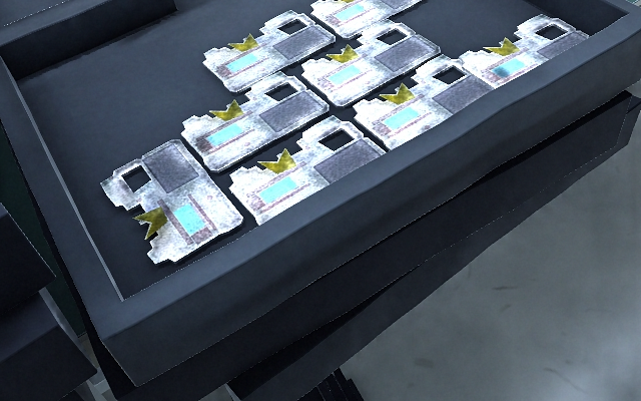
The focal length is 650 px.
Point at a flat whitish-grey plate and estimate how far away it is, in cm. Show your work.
Pixel: (257, 119)
Edge pixels: (194, 150), (306, 90)
Span in the image = √((306 - 194)² + (150 - 90)²) = 127 px
Real span ≈ 6.6 cm
Depth = focal length × real span / span in the image = 650 × 6.6 / 127 = 33.8 cm
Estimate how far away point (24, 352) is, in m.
0.225
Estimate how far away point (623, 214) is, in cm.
128.8
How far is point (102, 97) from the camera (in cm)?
35.1
